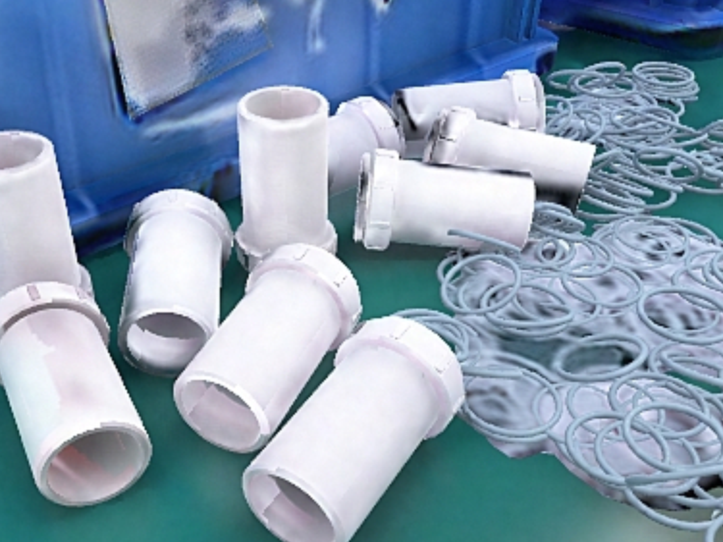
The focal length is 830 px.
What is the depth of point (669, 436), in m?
0.189
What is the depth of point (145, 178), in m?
0.262
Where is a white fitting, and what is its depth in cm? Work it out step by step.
Location: (394, 396)
Edge pixels: (277, 537), (433, 333)
Apparent span = √((433 - 277)² + (537 - 333)²) = 257 px
Physical span ≈ 5.4 cm
Depth = focal length · physical span / apparent span = 830 · 5.4 / 257 = 17.4 cm
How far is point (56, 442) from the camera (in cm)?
16.5
